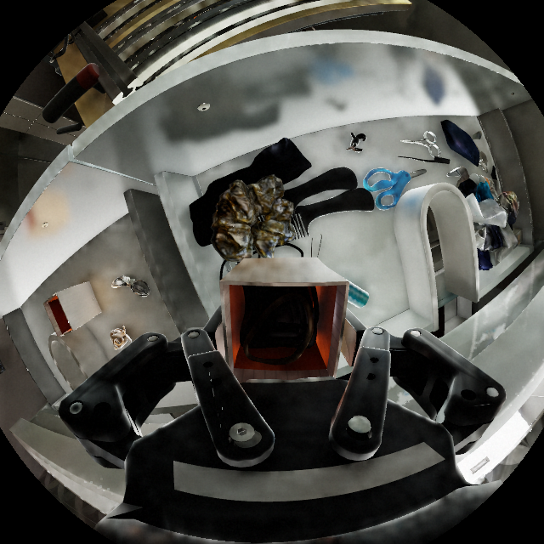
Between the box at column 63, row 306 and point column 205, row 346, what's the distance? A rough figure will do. approximately 37 centimetres
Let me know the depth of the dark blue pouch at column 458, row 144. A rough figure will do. approximately 23 centimetres
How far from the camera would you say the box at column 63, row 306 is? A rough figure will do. approximately 24 centimetres
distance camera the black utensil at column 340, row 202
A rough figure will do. approximately 28 centimetres
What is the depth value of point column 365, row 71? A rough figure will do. approximately 13 centimetres
